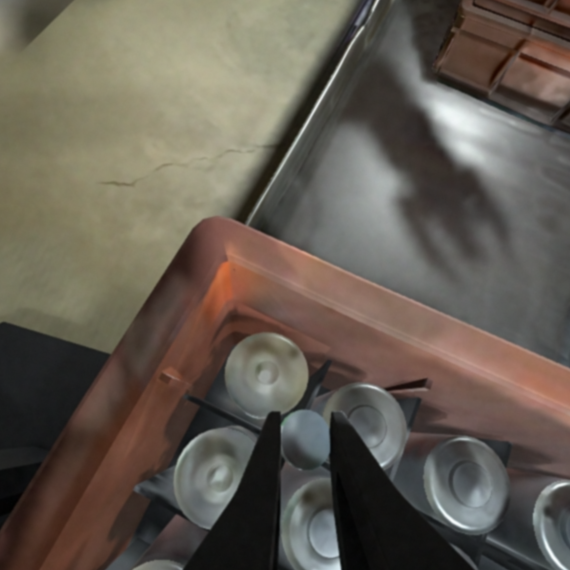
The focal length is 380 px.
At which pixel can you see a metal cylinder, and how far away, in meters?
(278, 371), 0.151 meters

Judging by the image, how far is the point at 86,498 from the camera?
11.0 centimetres

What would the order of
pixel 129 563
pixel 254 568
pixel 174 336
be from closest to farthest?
pixel 254 568, pixel 174 336, pixel 129 563

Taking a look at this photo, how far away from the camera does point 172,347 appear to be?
124 mm

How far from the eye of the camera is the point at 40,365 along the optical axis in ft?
2.862

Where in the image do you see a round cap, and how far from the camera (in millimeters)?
(306, 454), 103 millimeters

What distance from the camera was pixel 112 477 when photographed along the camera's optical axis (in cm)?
12.5

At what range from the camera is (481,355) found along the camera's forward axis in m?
0.124

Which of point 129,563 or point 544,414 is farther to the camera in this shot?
point 129,563

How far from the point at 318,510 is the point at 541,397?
8.3 cm

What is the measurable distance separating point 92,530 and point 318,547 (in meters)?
0.078

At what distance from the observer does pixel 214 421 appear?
23.0 cm

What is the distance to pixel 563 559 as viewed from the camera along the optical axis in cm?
13.6

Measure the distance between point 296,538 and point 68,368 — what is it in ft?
2.977

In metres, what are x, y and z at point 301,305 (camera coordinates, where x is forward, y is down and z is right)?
(0.139, 0.008, 0.006)

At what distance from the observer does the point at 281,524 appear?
135 mm

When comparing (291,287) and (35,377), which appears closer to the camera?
(291,287)

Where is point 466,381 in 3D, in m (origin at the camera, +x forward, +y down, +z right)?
(0.132, 0.033, 0.063)

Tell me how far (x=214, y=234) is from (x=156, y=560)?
0.372 ft
